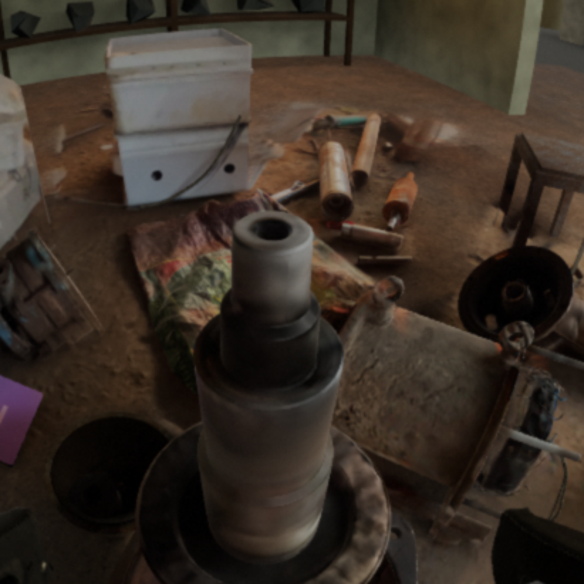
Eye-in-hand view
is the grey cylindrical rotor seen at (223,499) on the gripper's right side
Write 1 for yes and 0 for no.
0

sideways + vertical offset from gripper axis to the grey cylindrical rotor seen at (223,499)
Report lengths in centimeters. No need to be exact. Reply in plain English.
In the gripper frame, pointing the fingers straight at the grey cylindrical rotor seen at (223,499) calls for a shift of 1 cm left and 3 cm down.

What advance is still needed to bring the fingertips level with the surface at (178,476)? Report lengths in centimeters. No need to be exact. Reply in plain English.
Looking down the gripper's axis, the fingertips are behind the surface at (178,476) by 10 cm.

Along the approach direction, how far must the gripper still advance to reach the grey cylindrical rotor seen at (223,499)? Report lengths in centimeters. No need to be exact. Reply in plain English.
The forward offset of the grey cylindrical rotor seen at (223,499) from the gripper's fingertips along the tool axis is 5 cm.

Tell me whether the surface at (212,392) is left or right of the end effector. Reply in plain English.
Aligning the TCP with the surface at (212,392) requires a shift to the left.

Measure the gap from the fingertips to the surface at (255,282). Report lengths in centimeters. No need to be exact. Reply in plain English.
The gap between the jaw tips and the surface at (255,282) is about 5 cm.

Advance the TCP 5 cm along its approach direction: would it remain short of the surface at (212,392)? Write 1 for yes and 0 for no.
0

